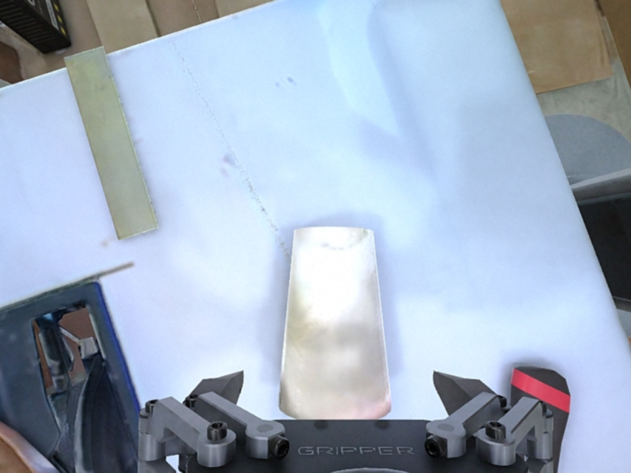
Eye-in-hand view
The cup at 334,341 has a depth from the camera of 23 cm.
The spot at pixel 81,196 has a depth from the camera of 31 cm.
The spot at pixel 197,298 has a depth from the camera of 30 cm.
